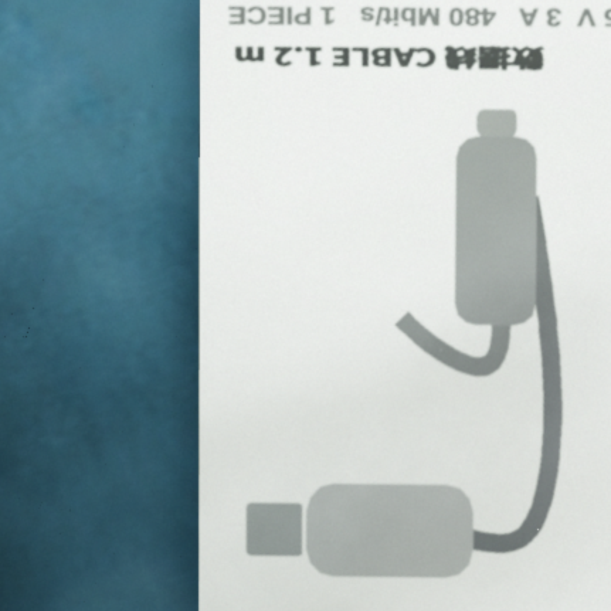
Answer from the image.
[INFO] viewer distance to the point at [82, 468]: 16.8 cm
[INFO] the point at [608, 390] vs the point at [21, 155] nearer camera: The point at [608, 390]
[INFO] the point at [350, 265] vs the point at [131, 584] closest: The point at [350, 265]
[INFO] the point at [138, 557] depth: 16.7 cm
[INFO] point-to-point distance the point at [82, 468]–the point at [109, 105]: 6.7 cm
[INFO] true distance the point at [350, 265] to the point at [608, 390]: 4.3 cm
